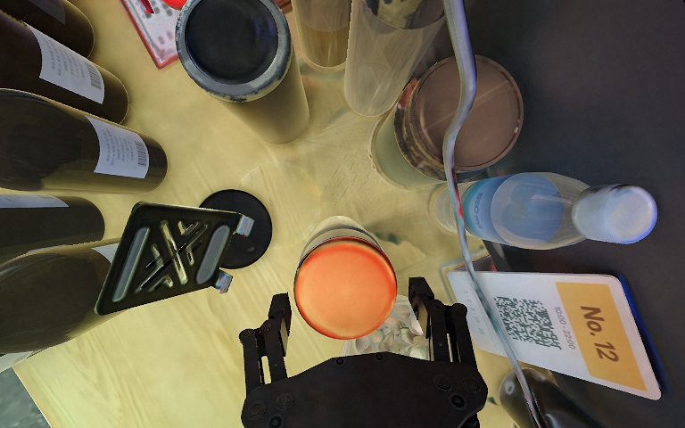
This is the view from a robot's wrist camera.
Let me know whether the water bottle at [500, 201] is farther from the camera than 50 cm. Yes or no?
Answer:
no
Which is closer to where the photo was taken from, the black phone stand at [221, 227] or the long cable at [451, 6]?
Answer:
long cable
Camera-wise, the clear flask at [380, 66] or point [302, 380], which is closer?
Answer:
point [302, 380]
Pick the nearer of point [149, 377] and point [437, 358].
Answer:
point [437, 358]
Answer this for the image: point [261, 5] closer to the camera than point [643, 373]? Yes or no?
Answer:
yes
